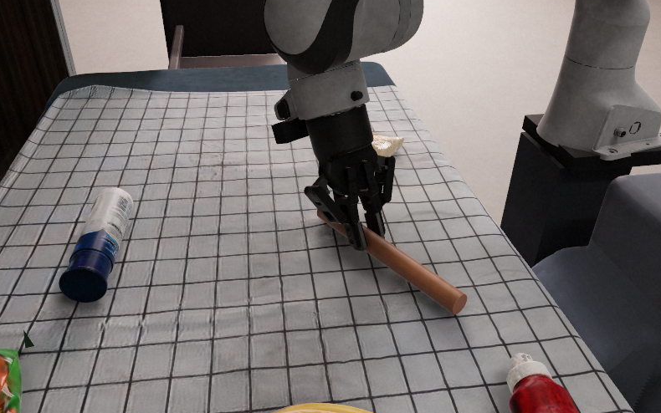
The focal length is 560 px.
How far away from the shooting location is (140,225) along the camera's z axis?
764mm

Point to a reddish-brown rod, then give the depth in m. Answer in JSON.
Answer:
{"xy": [410, 273], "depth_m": 0.645}

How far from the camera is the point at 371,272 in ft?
2.251

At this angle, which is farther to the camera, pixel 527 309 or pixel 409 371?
pixel 527 309

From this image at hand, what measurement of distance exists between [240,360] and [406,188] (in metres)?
0.399

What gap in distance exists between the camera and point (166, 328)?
1.985 feet

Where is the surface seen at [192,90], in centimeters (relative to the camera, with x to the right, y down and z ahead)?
(-28.7, -24.2, 117.4)

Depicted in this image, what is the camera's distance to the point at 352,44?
51.1 centimetres

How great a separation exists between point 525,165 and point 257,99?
54.0 centimetres

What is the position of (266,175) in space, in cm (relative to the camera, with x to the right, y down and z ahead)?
(-10.0, -4.8, 88.1)

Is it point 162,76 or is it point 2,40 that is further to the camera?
point 2,40

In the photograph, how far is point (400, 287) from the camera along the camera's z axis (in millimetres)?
664

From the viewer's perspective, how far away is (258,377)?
0.551 metres

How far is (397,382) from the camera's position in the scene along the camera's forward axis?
21.57 inches

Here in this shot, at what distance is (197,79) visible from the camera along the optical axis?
4.038 feet

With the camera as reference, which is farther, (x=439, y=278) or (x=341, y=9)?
(x=439, y=278)

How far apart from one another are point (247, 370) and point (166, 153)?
1.627 ft

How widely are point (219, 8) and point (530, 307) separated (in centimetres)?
165.9
